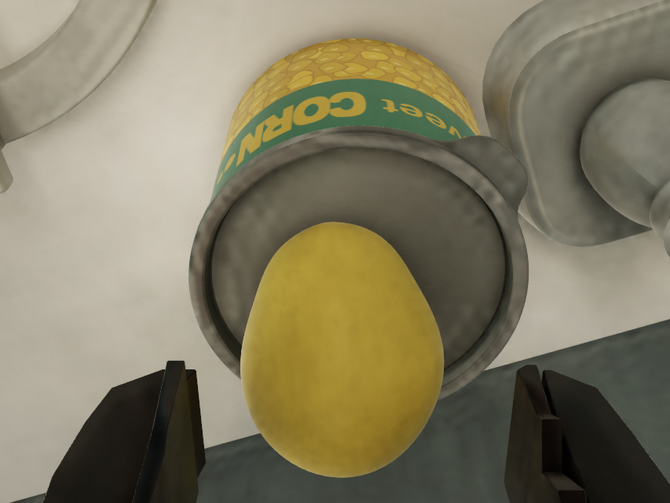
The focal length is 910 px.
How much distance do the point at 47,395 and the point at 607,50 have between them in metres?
0.18

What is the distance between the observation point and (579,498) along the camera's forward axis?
0.370 feet

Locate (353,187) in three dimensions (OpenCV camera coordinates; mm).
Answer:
(3, -12, 169)

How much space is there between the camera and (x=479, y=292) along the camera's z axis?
0.18 metres

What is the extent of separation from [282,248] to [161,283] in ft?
0.32

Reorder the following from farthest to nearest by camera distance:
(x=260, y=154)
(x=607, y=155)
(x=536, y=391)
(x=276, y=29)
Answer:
(x=276, y=29) > (x=607, y=155) > (x=260, y=154) > (x=536, y=391)

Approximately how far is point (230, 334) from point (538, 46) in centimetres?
9.0

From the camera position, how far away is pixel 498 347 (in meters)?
0.18

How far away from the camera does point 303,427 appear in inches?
5.68

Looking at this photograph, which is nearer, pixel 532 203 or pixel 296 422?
pixel 296 422

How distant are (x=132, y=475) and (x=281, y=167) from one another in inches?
2.57

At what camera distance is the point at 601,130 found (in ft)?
0.62

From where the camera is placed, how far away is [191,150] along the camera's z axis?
22.2 cm

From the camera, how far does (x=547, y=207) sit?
214mm

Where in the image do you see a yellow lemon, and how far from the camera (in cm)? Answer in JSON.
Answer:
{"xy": [355, 355], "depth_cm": 14.2}

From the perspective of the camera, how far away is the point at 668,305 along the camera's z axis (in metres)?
0.25

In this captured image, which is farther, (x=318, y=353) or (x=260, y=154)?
(x=260, y=154)

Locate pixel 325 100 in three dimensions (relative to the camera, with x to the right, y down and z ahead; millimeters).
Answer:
(-2, -29, 177)
